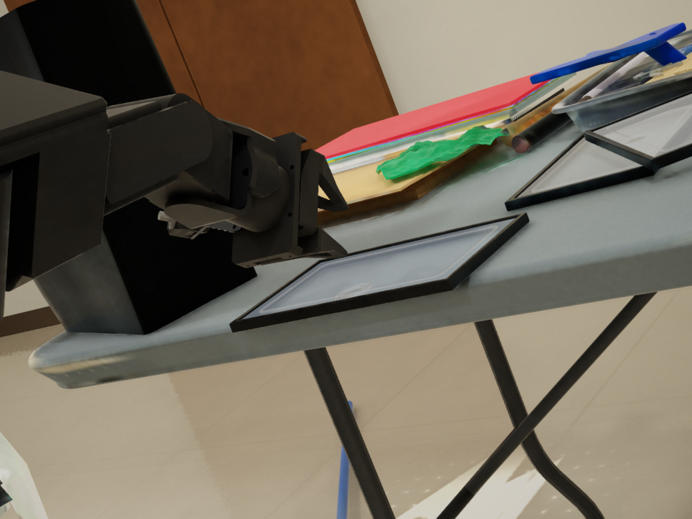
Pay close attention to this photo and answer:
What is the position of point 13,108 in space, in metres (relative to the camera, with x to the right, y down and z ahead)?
(-0.182, -0.083, 0.664)

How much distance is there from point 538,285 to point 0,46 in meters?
0.570

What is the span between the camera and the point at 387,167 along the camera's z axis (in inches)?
56.28

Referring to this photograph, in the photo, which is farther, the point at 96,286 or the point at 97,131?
the point at 96,286

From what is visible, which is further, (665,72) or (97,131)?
(665,72)

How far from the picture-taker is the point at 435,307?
39.32 inches

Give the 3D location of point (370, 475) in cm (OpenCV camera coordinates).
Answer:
(2.8, 24.7, 139.1)

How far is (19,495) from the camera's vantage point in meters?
2.104

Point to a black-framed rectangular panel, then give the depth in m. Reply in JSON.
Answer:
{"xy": [427, 266], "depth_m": 1.009}

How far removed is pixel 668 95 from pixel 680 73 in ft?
0.100

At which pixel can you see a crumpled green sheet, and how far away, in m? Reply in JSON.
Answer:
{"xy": [434, 153], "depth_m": 1.423}

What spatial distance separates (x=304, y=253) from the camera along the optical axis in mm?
973

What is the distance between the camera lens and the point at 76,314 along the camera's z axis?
4.398 ft

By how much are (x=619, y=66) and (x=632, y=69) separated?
8.2 centimetres

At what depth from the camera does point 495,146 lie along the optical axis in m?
1.494

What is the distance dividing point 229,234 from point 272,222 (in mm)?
316

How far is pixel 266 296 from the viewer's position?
117.8 cm

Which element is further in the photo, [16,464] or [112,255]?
[16,464]

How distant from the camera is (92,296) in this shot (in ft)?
4.212
